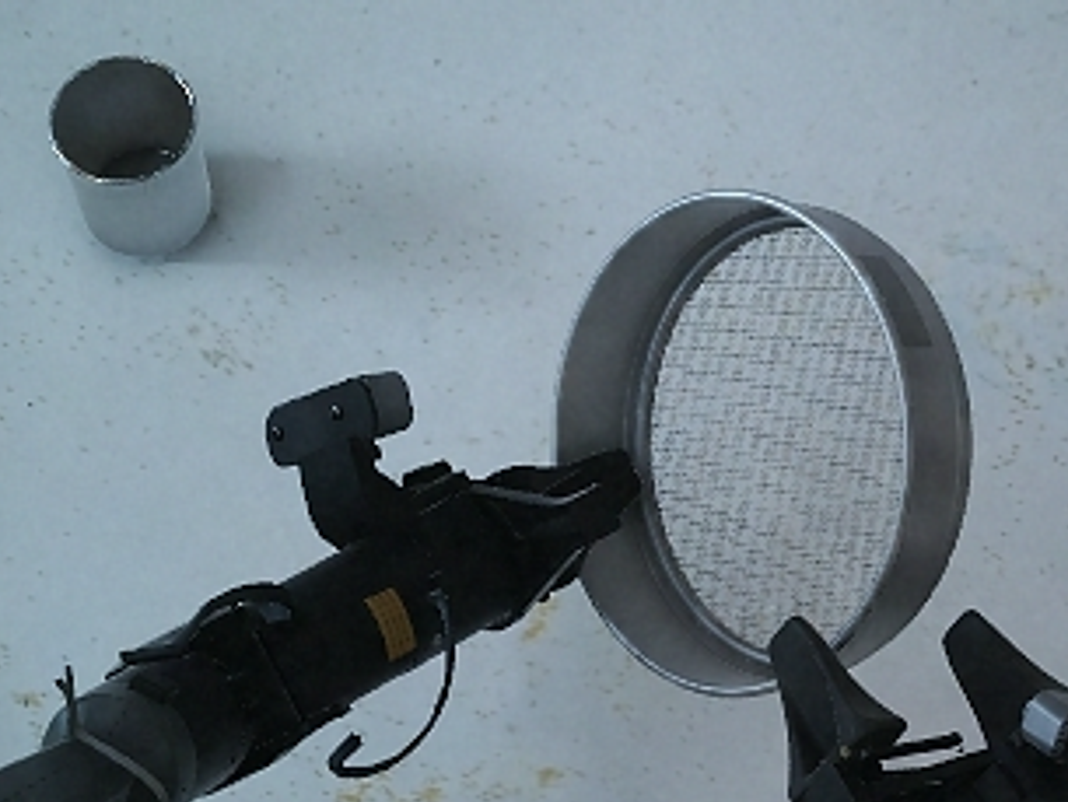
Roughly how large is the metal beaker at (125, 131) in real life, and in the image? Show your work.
True span ≈ 9.6 cm
Edge pixels: (114, 56), (143, 254)
Apparent span = sqrt((143 - 114)^2 + (254 - 56)^2) = 200 px
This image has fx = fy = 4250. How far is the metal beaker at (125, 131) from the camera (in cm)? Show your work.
Distance = focal length * true span / apparent span = 4250 * 9.6 / 200 = 204.0 cm
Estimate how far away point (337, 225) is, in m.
2.05
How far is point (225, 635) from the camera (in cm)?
166.6
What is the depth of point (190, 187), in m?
2.01
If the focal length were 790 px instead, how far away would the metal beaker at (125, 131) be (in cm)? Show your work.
Distance = focal length * true span / apparent span = 790 * 9.6 / 200 = 37.9 cm
